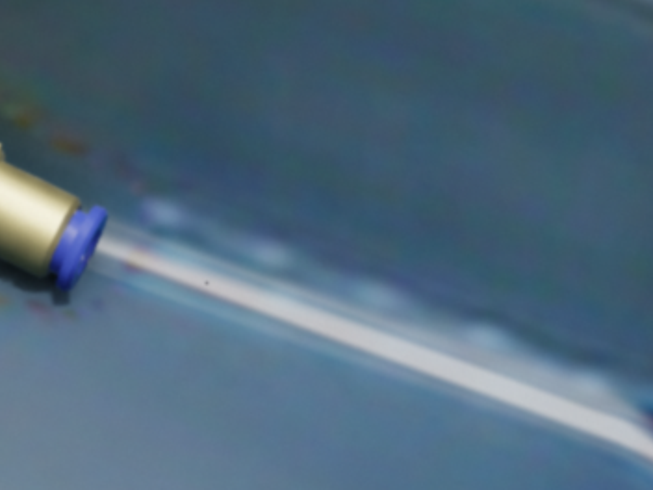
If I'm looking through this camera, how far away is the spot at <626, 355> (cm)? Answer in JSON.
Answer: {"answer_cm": 49.3}
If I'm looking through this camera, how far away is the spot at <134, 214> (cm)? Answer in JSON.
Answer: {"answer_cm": 49.6}
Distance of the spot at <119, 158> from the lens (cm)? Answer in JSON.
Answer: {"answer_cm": 49.4}
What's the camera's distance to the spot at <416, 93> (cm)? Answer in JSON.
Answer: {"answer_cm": 47.7}
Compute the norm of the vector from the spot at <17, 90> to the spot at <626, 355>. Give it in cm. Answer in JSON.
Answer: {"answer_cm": 9.2}
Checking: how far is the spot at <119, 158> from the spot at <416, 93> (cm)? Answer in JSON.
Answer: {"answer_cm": 4.5}
